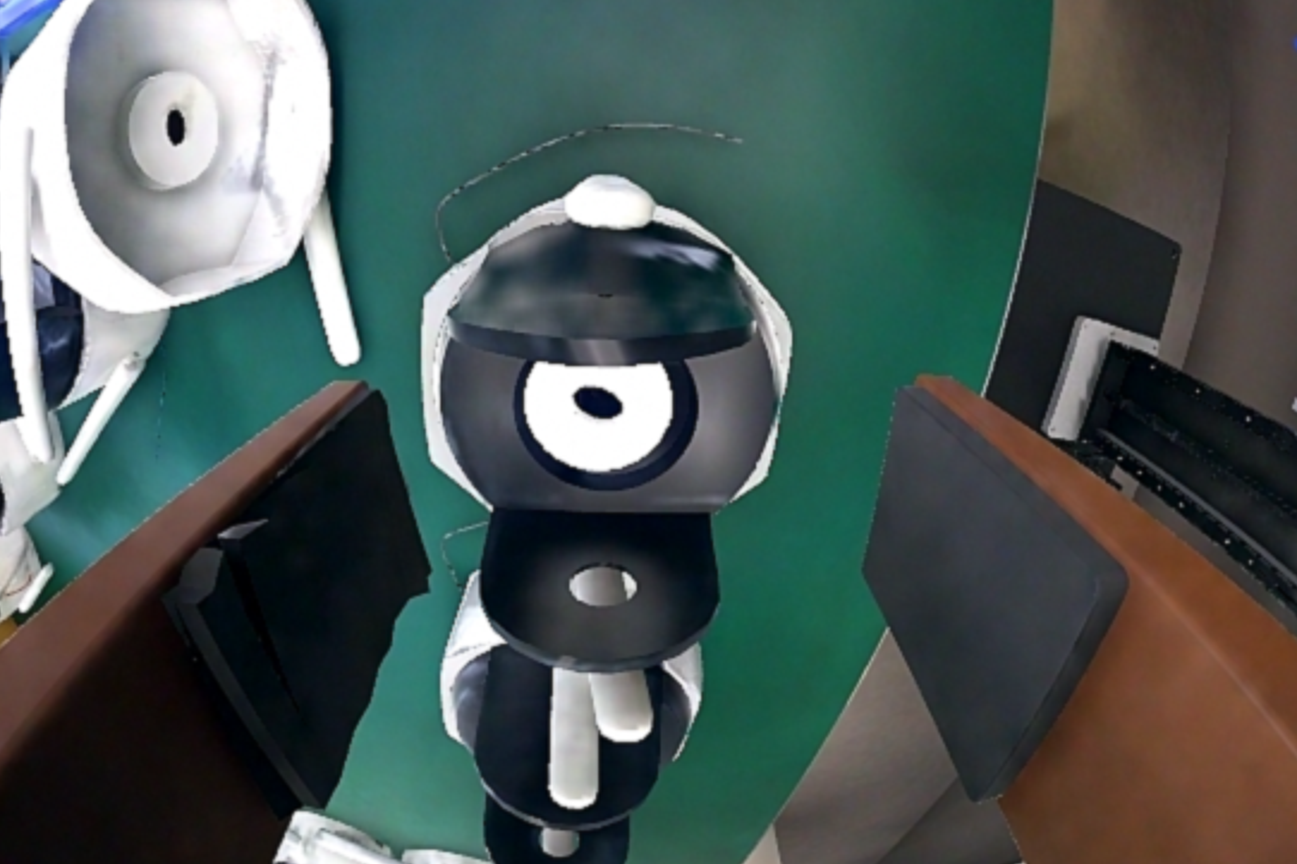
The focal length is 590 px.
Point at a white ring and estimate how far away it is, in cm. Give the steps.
Position in the image: (568, 429)
Opposite edges: (526, 415), (669, 418)
Span in the image = sqrt((669 - 526)**2 + (418 - 415)**2) = 143 px
True span ~ 4.2 cm
Distance from the camera = focal length * true span / span in the image = 590 * 4.2 / 143 = 17.3 cm
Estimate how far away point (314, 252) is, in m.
0.220
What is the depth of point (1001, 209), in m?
0.220
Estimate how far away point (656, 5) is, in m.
0.196
